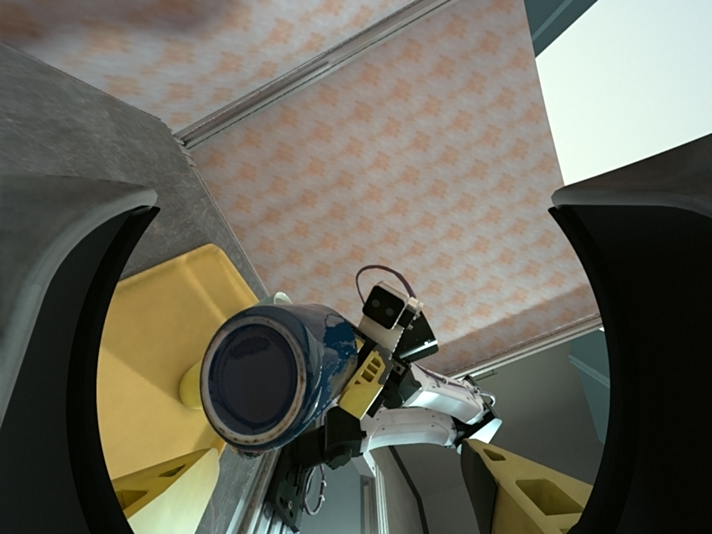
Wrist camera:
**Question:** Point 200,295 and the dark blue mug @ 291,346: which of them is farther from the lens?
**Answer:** point 200,295

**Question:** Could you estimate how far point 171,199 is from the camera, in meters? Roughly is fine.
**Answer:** 0.45 m

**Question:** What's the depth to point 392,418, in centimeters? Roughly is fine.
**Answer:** 44 cm

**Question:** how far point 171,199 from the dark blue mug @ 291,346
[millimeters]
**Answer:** 502 mm

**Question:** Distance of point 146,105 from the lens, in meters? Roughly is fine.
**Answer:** 0.47 m

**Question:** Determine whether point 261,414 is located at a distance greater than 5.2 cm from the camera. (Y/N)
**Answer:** Y

